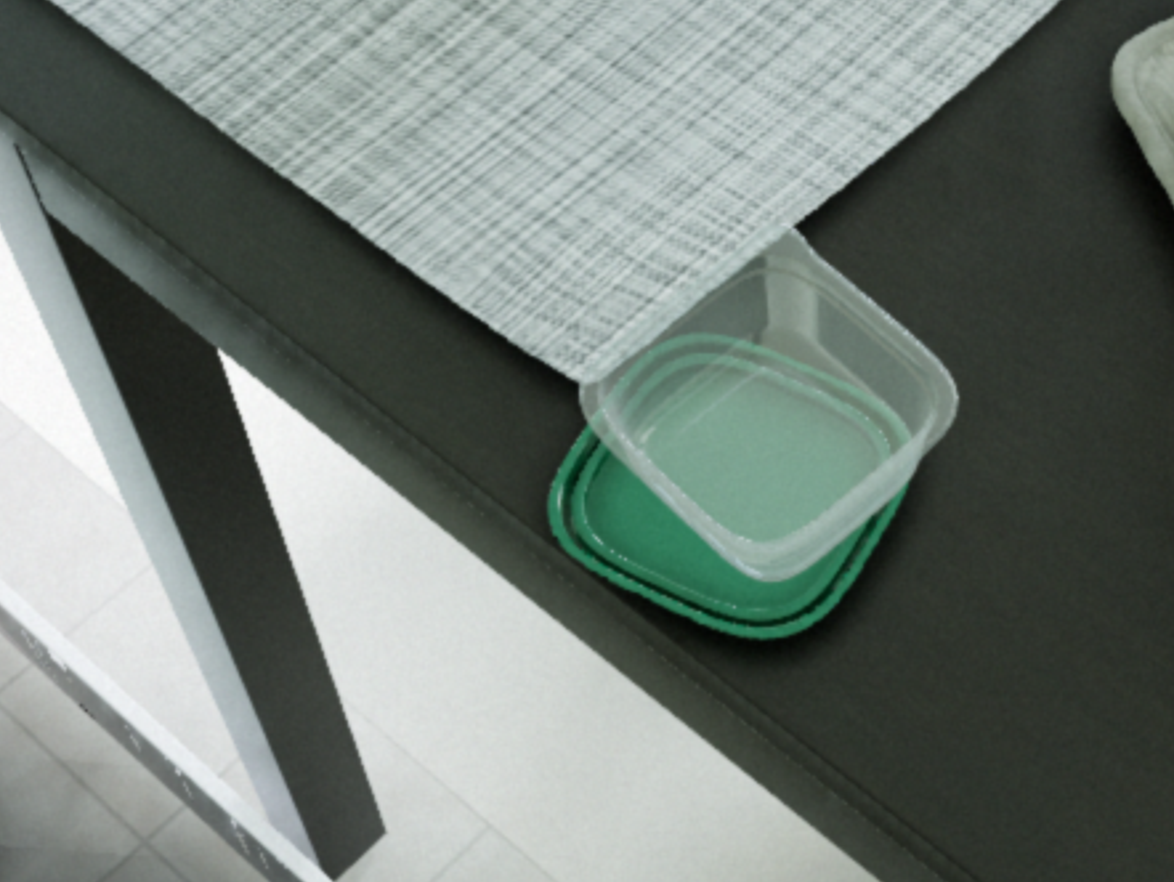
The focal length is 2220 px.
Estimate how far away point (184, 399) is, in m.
0.98
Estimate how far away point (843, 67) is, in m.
0.74
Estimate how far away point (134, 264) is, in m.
0.81
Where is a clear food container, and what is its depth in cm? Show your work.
Pixel: (819, 378)
Opposite edges: (669, 300), (879, 510)
Size in pixels = sqrt((879 - 669)**2 + (510 - 300)**2) = 297 px
Physical size ~ 8.6 cm
Distance = focal length * physical size / size in pixels = 2220 * 8.6 / 297 = 64.3 cm
